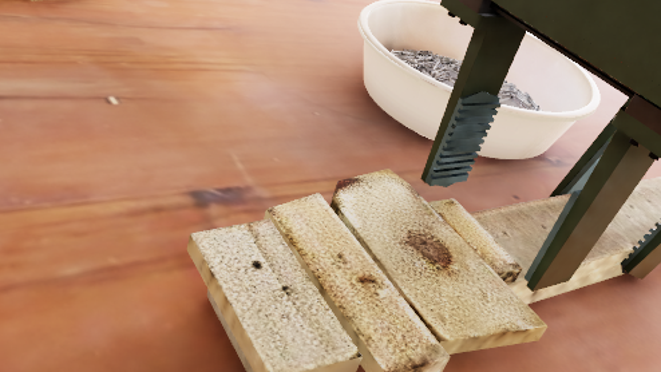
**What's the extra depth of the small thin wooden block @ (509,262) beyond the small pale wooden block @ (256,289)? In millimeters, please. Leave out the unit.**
52

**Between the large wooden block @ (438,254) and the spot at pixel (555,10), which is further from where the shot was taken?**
large wooden block @ (438,254)

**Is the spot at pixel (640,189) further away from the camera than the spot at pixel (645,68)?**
Yes.

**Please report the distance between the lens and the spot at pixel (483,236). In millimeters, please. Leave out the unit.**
291

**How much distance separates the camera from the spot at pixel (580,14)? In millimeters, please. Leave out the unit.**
220

